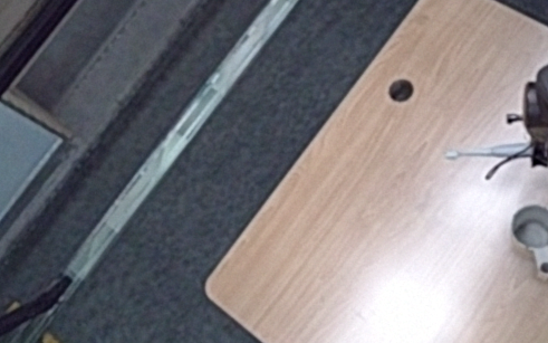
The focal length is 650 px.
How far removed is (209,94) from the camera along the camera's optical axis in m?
2.089

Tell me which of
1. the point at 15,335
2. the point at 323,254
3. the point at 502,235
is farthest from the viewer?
the point at 15,335

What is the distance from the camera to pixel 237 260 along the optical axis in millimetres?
1263

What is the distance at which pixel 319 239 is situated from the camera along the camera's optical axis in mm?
1228

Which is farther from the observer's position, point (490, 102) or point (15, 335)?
point (15, 335)

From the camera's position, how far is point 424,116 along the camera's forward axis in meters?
1.246

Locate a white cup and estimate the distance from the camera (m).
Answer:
[541,221], 1.102 m

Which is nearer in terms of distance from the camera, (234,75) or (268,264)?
(268,264)

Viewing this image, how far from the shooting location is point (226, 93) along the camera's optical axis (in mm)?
2076

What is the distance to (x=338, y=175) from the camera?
125.8 centimetres

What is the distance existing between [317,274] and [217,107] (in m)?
0.991

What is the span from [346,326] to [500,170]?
15.59 inches

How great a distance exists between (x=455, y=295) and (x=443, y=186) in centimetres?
20.2

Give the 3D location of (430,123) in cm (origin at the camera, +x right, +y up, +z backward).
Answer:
(29.7, 9.0, -123.8)

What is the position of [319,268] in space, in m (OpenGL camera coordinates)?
(0.086, -0.182, -1.210)

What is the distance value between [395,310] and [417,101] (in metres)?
0.402

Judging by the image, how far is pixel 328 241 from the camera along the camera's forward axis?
1.222 meters

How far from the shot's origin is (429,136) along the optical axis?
1.230m
